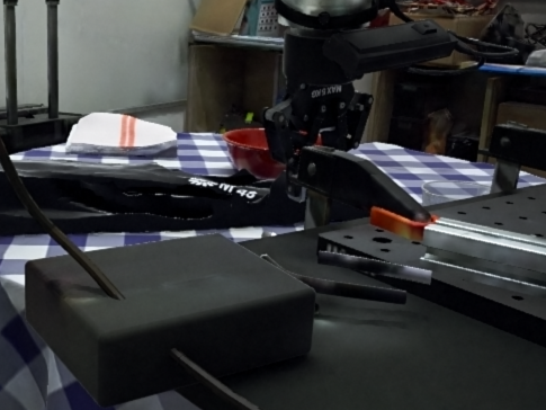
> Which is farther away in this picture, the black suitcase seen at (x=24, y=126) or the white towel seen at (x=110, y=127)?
The black suitcase
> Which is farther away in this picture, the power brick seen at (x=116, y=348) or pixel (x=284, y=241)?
Pixel (x=284, y=241)
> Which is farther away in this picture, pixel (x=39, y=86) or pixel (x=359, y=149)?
Pixel (x=39, y=86)
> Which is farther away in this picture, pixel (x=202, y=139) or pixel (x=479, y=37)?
Pixel (x=479, y=37)
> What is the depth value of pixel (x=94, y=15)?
About 2.52 m
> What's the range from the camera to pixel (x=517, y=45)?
About 2.44 m
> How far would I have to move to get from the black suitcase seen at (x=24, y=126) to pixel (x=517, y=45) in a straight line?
About 1.39 m
